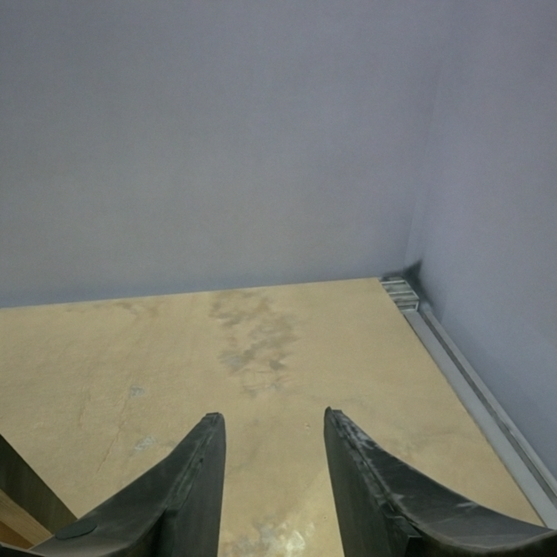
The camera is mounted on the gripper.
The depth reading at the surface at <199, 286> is 0.674 m.
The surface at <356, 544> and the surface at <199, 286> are 0.588 m apart.
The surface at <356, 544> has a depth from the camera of 0.104 m.
